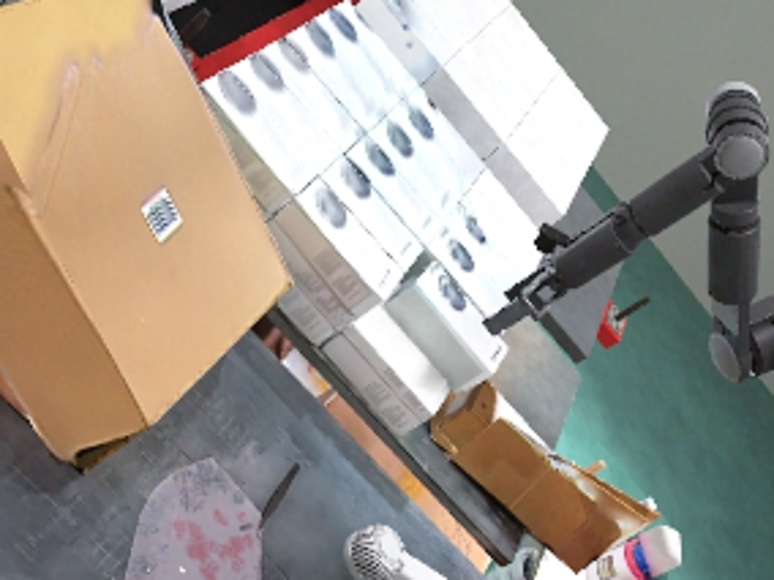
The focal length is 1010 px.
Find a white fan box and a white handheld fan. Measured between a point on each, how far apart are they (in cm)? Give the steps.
White fan box: pixel (350, 249), depth ≈ 109.6 cm
White handheld fan: pixel (374, 556), depth ≈ 103.9 cm
Difference across the image ≈ 32.7 cm
Depth difference = 109.6 − 103.9 = 5.7 cm
Distance = √(difference across the image² + depth difference²) = √(32.7² + 5.7²) = 33.2 cm
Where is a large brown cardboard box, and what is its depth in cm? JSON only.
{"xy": [36, 251], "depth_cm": 73.5}
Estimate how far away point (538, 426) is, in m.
1.453
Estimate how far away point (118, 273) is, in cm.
79.5
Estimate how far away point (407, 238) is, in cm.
119.3
